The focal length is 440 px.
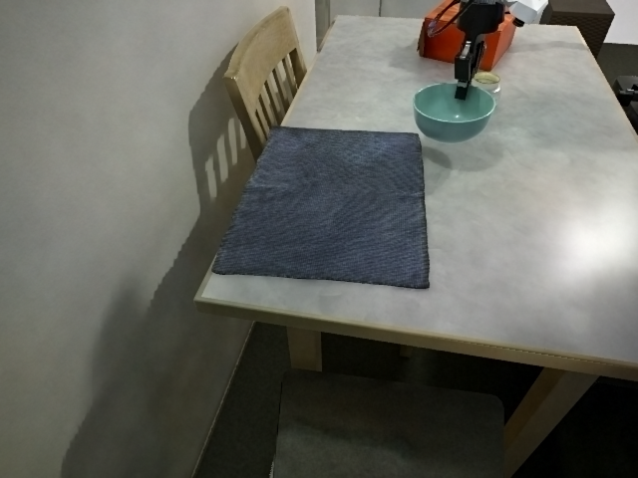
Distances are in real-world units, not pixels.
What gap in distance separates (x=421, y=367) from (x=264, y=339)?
51.2cm

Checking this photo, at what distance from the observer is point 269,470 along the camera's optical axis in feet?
3.886

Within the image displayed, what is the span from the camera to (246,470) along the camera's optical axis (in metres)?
1.185

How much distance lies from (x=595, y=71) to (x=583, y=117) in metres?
0.260

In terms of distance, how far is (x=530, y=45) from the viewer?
4.170 ft

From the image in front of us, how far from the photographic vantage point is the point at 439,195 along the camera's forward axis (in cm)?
80.5

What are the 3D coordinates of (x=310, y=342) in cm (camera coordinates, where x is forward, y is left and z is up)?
(86.2, 1.6, -20.1)

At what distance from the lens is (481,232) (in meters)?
0.735

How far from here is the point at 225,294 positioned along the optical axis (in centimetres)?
65.4

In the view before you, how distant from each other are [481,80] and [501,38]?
19.3 centimetres

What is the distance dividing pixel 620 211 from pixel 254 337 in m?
1.091

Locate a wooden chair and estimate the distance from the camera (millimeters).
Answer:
[277, 24], 1099 millimeters

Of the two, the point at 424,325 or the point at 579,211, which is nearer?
the point at 424,325

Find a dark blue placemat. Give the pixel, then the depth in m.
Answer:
(312, 185), 0.827 m

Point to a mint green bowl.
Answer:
[460, 117]

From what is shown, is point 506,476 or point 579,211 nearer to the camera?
point 579,211

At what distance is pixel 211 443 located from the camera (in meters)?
1.237

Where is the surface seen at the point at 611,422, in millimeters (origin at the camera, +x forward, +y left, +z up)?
(1256, -829, -521)

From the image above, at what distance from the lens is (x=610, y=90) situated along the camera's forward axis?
1.073 m

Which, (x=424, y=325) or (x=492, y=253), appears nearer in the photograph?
(x=424, y=325)
